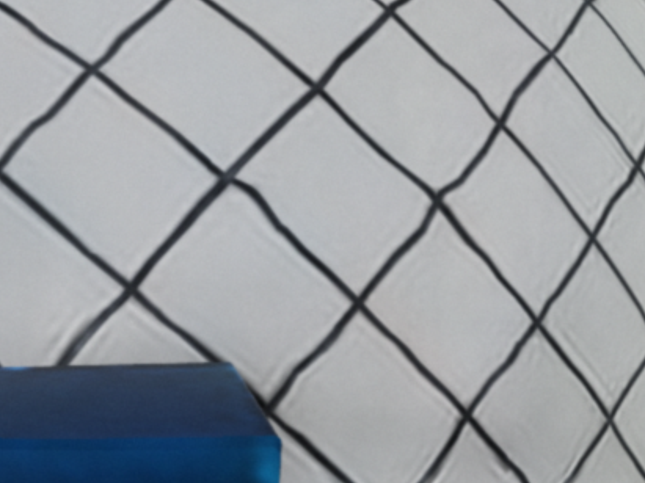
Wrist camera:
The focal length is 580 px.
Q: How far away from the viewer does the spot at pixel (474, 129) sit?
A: 0.175 metres or so.
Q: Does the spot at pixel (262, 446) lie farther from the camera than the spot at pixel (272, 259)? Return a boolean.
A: False
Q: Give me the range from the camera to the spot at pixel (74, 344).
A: I'd estimate 0.131 metres.
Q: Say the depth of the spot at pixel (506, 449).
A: 0.165 metres or so.
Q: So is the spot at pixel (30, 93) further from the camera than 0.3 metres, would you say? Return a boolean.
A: False
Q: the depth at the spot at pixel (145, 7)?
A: Looks like 0.150 metres.
